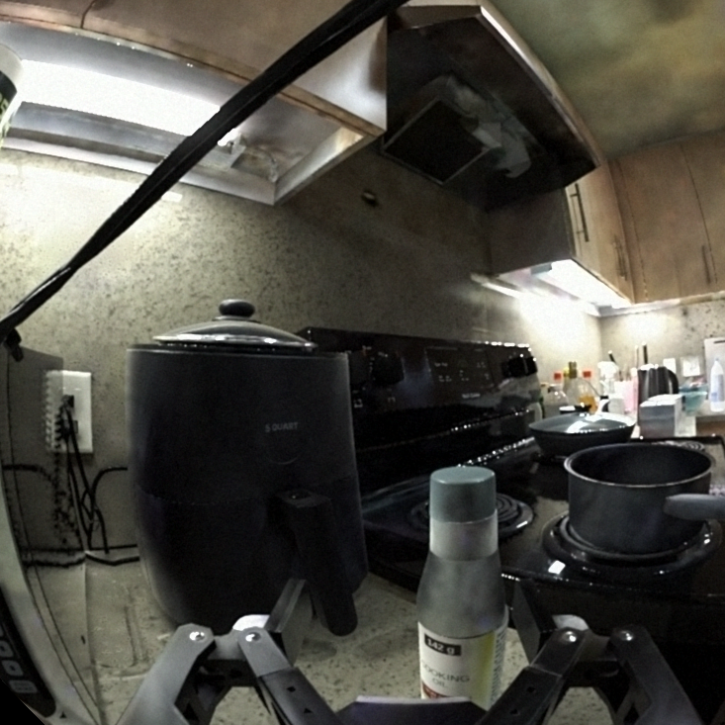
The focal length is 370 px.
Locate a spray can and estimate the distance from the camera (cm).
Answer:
(447,631), 16.0 cm

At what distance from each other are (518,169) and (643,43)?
2.941 feet

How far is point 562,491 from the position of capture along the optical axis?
54.7 cm

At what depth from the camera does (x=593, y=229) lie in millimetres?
1117

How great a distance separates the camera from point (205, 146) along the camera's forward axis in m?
0.10

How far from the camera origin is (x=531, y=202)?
102.6 centimetres

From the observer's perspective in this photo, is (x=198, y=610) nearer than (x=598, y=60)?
Yes

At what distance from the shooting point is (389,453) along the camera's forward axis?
0.64 m

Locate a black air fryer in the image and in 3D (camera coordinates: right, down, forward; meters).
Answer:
(301, 405), at (-0.059, 0.041, 0.356)

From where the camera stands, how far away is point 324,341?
57.7cm

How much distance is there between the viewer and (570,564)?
12.08 inches

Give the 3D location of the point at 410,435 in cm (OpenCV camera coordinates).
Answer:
(9.0, 14.1, 70.3)

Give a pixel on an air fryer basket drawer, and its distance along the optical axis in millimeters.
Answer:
[201, 586], 280 millimeters

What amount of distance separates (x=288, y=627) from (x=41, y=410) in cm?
28.2

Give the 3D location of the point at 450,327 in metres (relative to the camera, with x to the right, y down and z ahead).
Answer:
(0.236, -0.092, 0.982)

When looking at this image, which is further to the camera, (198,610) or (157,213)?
(157,213)

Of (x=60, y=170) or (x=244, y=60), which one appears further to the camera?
(x=60, y=170)

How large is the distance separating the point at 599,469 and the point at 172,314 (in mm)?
667

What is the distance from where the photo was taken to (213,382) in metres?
0.30

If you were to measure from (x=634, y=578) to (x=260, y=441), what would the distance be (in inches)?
14.76
